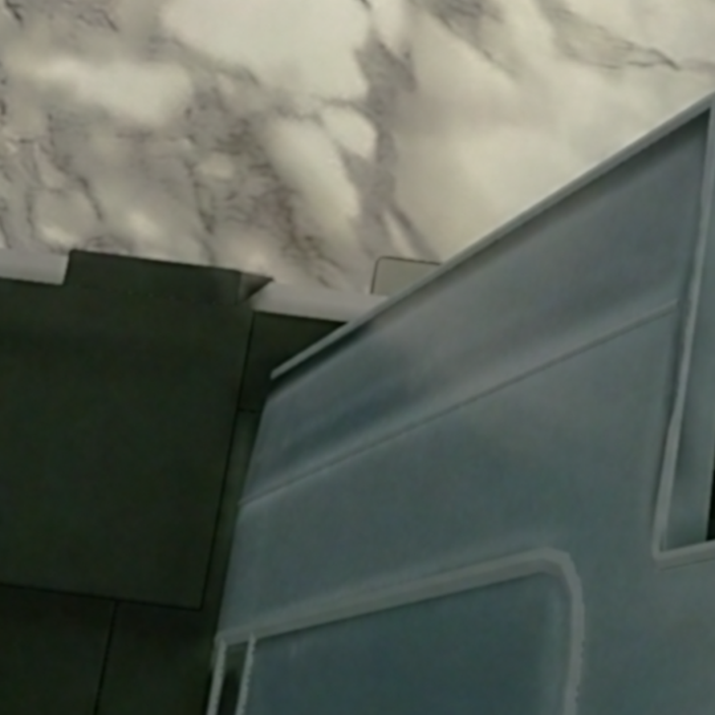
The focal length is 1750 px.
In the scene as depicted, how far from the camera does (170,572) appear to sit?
0.215 m

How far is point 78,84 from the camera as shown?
0.468 metres

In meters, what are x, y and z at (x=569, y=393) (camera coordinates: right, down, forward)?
(0.017, 0.003, 0.139)

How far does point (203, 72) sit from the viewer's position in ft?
1.530

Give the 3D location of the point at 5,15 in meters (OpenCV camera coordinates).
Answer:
(-0.092, -0.090, 0.476)

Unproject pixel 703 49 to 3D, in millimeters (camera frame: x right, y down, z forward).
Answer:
(91, -81, 458)

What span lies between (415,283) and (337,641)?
0.124 feet

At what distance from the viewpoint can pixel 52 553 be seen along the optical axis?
21.7 cm

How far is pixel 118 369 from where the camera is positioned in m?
0.224

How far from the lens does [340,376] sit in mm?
197

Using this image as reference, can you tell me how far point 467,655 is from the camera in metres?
0.145

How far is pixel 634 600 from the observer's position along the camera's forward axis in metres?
0.121

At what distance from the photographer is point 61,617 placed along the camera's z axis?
0.707 ft
